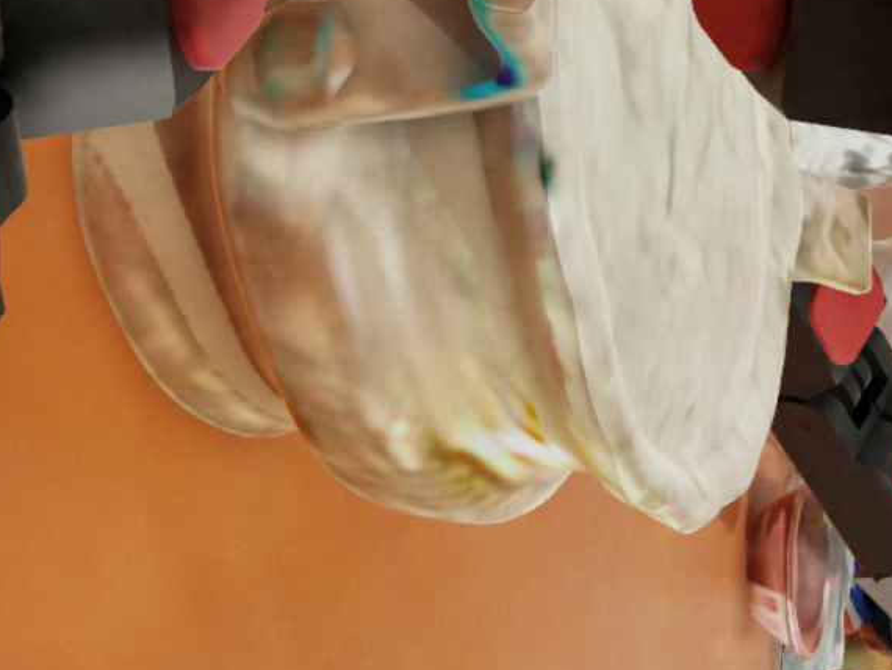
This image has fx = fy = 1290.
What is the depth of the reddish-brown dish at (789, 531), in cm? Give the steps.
Actual size ~ 8.2 cm
Edges: (783, 643), (792, 490)
Size in the image = sqrt((792 - 783)**2 + (643 - 490)**2) = 153 px
Depth = focal length * actual size / size in the image = 1290 * 8.2 / 153 = 69.1 cm
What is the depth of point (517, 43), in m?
0.175
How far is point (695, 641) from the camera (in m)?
0.626
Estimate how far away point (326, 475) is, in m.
0.342
